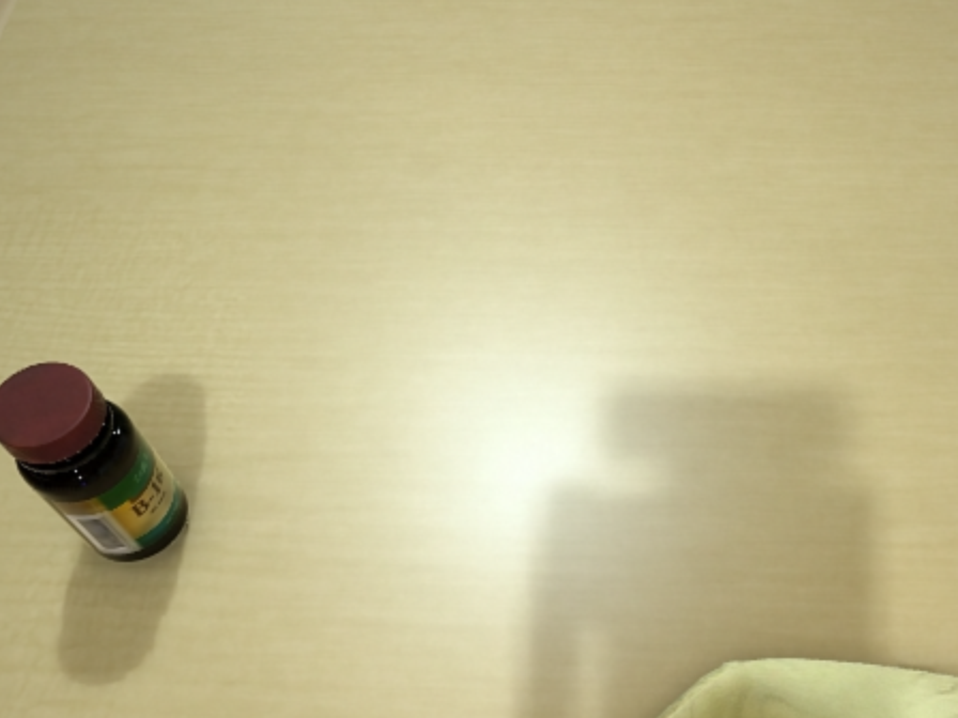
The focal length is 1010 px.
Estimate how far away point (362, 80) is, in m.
0.612
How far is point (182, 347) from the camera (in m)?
0.516
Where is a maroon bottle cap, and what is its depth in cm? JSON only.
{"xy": [41, 411], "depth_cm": 38.3}
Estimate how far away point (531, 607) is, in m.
0.444
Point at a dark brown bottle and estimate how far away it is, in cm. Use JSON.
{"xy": [127, 486], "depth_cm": 41.4}
